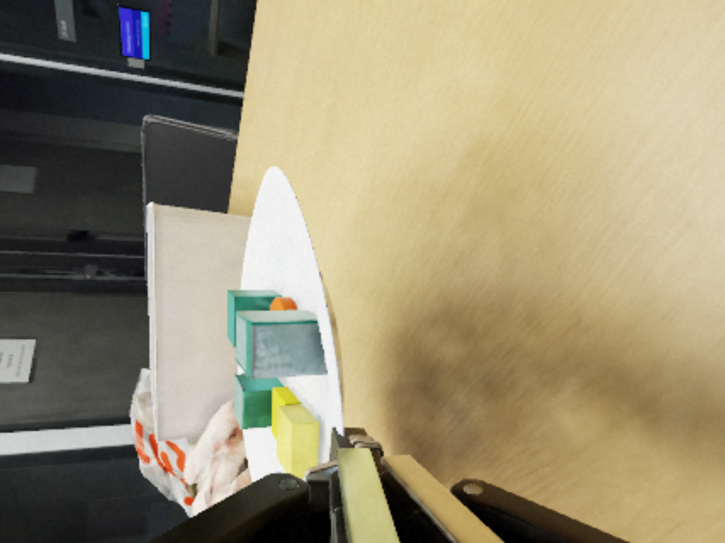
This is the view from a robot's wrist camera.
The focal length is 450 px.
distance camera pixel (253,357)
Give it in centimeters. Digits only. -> 19.1
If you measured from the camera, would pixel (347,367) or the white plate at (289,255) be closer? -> white plate at (289,255)
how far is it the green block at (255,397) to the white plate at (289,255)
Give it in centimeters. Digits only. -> 9.0
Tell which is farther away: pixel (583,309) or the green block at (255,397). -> green block at (255,397)
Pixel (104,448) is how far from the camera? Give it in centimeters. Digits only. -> 165.5
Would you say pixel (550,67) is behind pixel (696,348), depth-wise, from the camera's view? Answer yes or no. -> Yes
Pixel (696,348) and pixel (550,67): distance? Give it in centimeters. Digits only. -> 14.5
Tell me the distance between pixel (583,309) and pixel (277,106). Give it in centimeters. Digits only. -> 53.2
